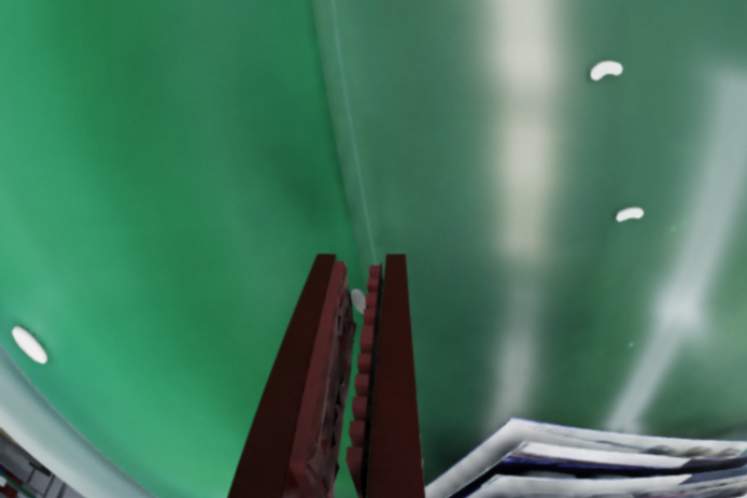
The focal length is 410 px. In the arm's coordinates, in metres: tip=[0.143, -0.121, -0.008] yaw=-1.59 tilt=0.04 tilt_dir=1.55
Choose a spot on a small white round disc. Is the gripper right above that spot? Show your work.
Small white round disc: pixel (27, 344)
Spot straight below the gripper: (376, 235)
Error right in the image: about -0.220 m
Error up in the image: about -0.084 m
Image right, in the arm's axes = (cos(yaw), sin(yaw)) = (cos(-1.59), sin(-1.59)) = (-0.019, -1.000)
Image up, in the arm's axes = (-sin(yaw), cos(yaw)) = (1.000, -0.019)
Move = error right * image right + error up * image up = -0.220 * (-0.019, -1.000) + (-0.084) * (1.000, -0.019) = (-0.080, 0.222) m
Target = tip + move = (0.143, -0.121) + (-0.080, 0.222) = (0.063, 0.101) m
Length of the move = sqrt((-0.080)^2 + 0.222^2) = 0.236 m
Lined up (within 0.02 m)? 0.236 >= 0.02, so no
